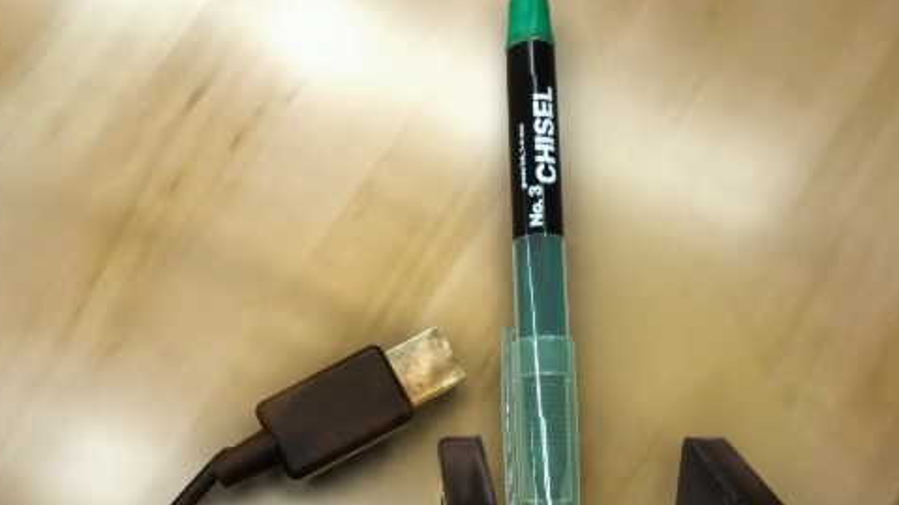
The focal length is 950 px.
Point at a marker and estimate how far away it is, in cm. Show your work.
Location: (528, 40)
Endpoints: (508, 162), (561, 160)
Span in pixels = sqrt((561 - 508)^2 + (162 - 160)^2) = 53 px
Physical span: about 1.0 cm
Distance = focal length * physical span / span in pixels = 950 * 1.0 / 53 = 17.9 cm
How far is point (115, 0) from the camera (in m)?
0.212
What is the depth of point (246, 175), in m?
0.204
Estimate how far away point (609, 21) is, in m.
0.210
